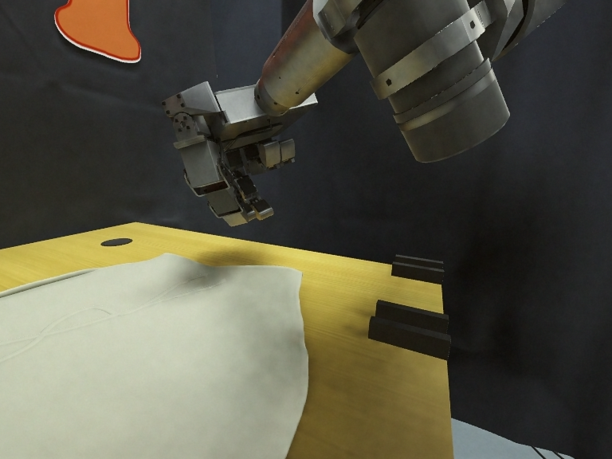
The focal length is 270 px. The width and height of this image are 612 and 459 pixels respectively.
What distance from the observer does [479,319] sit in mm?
846

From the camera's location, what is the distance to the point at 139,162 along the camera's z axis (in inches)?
28.78

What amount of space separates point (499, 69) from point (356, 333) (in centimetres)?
84.7

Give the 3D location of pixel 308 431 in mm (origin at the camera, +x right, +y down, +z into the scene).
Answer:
(1, 141, 191)

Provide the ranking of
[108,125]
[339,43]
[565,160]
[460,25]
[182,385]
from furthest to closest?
[565,160]
[108,125]
[182,385]
[339,43]
[460,25]

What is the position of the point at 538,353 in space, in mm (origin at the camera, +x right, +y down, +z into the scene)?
(705, 380, 863)

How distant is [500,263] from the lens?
0.800 meters

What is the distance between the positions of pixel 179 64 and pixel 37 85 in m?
0.339

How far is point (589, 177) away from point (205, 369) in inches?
37.87

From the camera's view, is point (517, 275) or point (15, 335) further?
point (517, 275)

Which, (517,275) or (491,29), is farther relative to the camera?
(517,275)

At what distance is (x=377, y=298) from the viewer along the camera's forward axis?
1.252 ft

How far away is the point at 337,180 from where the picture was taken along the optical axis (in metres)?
1.022

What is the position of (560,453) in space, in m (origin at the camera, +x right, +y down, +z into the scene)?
(0.850, 0.756, 0.952)

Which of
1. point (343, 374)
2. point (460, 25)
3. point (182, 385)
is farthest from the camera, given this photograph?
point (343, 374)

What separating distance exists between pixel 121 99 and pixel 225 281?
553 millimetres

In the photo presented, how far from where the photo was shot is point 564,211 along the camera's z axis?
0.742 m

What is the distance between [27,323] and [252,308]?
24.1cm

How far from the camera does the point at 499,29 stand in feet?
0.566

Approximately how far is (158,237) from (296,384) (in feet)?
1.784

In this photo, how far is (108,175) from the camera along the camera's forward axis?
66.8 centimetres

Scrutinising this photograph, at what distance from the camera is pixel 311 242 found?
1.040m
